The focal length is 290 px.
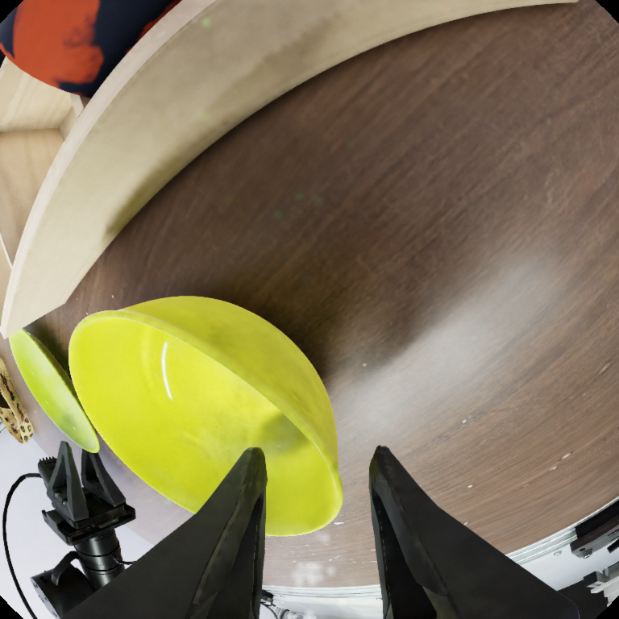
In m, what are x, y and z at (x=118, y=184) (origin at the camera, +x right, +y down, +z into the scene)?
(-0.059, -0.039, 0.071)

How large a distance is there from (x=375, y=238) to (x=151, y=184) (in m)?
0.081

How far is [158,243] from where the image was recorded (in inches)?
4.33

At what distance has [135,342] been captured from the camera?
11.0 cm

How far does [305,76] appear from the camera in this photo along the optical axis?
6.8 centimetres

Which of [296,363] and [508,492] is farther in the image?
[508,492]

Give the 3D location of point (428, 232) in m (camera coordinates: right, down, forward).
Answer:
(0.037, -0.024, 0.084)

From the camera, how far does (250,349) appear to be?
68 mm

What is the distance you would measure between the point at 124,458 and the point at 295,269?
0.390 feet

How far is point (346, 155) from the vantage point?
0.263 ft

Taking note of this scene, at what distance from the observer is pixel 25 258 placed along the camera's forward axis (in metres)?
0.062

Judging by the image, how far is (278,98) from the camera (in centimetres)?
7.6

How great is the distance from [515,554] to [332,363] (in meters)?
0.305

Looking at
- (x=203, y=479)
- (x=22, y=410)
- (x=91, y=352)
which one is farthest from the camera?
(x=22, y=410)

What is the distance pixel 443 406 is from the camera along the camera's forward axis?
10.9 cm

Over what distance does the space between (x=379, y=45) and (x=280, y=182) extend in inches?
2.26

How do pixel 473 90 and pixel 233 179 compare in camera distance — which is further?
pixel 233 179
